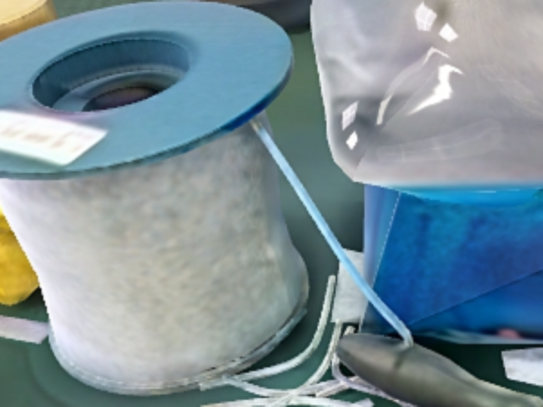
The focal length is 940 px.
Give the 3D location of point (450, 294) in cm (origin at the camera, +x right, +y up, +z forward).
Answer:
(8.0, -4.1, 41.4)

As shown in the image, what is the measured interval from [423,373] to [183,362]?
0.379 feet

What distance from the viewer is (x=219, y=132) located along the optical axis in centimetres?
37.6

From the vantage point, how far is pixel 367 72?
0.375 meters

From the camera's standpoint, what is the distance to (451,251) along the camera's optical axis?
0.413 m

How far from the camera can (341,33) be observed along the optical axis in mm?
412

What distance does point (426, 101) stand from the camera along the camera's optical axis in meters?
0.354

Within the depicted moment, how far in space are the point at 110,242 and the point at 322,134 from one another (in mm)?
254

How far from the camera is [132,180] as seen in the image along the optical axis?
392 mm

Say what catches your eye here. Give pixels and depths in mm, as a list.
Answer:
- dark handled screwdriver (435,388): 394 mm

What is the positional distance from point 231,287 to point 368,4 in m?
0.142

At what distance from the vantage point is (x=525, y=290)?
39.4 centimetres

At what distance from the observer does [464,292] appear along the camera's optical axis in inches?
16.07

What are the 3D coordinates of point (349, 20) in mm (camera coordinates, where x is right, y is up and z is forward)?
(34, 80, 413)
